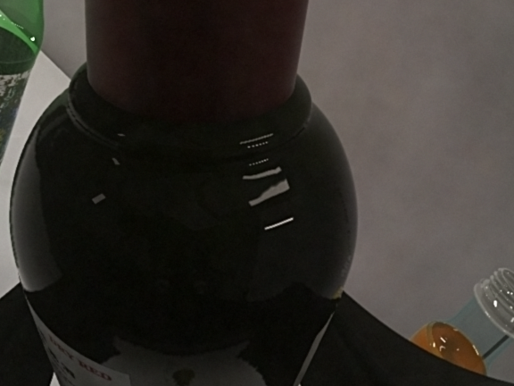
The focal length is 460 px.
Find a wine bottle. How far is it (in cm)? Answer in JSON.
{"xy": [176, 359], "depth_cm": 5.5}
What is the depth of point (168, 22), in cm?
4.8
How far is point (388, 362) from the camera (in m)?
0.07
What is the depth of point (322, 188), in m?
0.06
